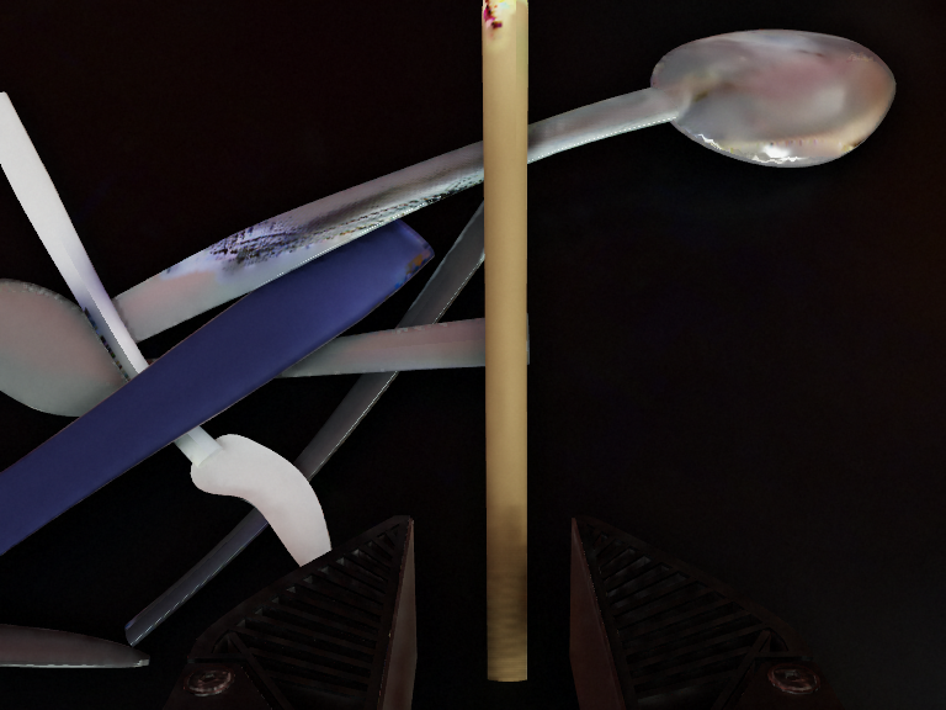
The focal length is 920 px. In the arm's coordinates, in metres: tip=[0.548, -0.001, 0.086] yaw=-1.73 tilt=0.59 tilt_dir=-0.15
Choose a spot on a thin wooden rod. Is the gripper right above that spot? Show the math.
Thin wooden rod: pixel (509, 259)
Spot straight below the gripper: (492, 591)
Gap right in the image ~ 0.003 m
Gap up in the image ~ 0.060 m
Image right, in the arm's axes = (cos(yaw), sin(yaw)) = (cos(-1.73), sin(-1.73)) = (-0.159, -0.987)
Image up, in the arm's axes = (-sin(yaw), cos(yaw)) = (0.987, -0.159)
Move = gap right * image right + gap up * image up = 0.003 * (-0.159, -0.987) + 0.060 * (0.987, -0.159) = (0.059, -0.013) m
Goal = tip + move = (0.548, -0.001) + (0.059, -0.013) = (0.607, -0.014) m
Distance to move = sqrt(0.059**2 + (-0.013)**2) = 0.060 m
Lined up (within 0.02 m)? 0.060 >= 0.02, so no
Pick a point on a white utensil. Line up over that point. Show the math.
White utensil: pixel (219, 461)
Spot straight below the gripper: (492, 591)
Gap right in the image ~ -0.053 m
Gap up in the image ~ 0.026 m
Image right, in the arm's axes = (cos(yaw), sin(yaw)) = (cos(-1.73), sin(-1.73)) = (-0.159, -0.987)
Image up, in the arm's axes = (-sin(yaw), cos(yaw)) = (0.987, -0.159)
Move = gap right * image right + gap up * image up = -0.053 * (-0.159, -0.987) + 0.026 * (0.987, -0.159) = (0.034, 0.048) m
Goal = tip + move = (0.548, -0.001) + (0.034, 0.048) = (0.582, 0.047) m
Distance to move = sqrt(0.034**2 + 0.048**2) = 0.059 m
Already lined up (within 0.02 m)? 0.059 >= 0.02, so no
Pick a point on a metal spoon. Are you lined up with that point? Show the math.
Metal spoon: pixel (774, 116)
Spot straight below the gripper: (492, 591)
Gap right in the image ~ 0.059 m
Gap up in the image ~ 0.095 m
Image right, in the arm's axes = (cos(yaw), sin(yaw)) = (cos(-1.73), sin(-1.73)) = (-0.159, -0.987)
Image up, in the arm's axes = (-sin(yaw), cos(yaw)) = (0.987, -0.159)
Move = gap right * image right + gap up * image up = 0.059 * (-0.159, -0.987) + 0.095 * (0.987, -0.159) = (0.084, -0.073) m
Goal = tip + move = (0.548, -0.001) + (0.084, -0.073) = (0.632, -0.074) m
Distance to move = sqrt(0.084**2 + (-0.073)**2) = 0.111 m
Lined up (within 0.02 m)? 0.111 >= 0.02, so no
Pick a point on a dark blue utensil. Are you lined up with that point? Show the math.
Dark blue utensil: pixel (299, 327)
Spot straight below the gripper: (492, 591)
Gap right in the image ~ -0.038 m
Gap up in the image ~ 0.051 m
Image right, in the arm's axes = (cos(yaw), sin(yaw)) = (cos(-1.73), sin(-1.73)) = (-0.159, -0.987)
Image up, in the arm's axes = (-sin(yaw), cos(yaw)) = (0.987, -0.159)
Move = gap right * image right + gap up * image up = -0.038 * (-0.159, -0.987) + 0.051 * (0.987, -0.159) = (0.056, 0.029) m
Goal = tip + move = (0.548, -0.001) + (0.056, 0.029) = (0.604, 0.028) m
Distance to move = sqrt(0.056**2 + 0.029**2) = 0.063 m
Lined up (within 0.02 m)? 0.063 >= 0.02, so no
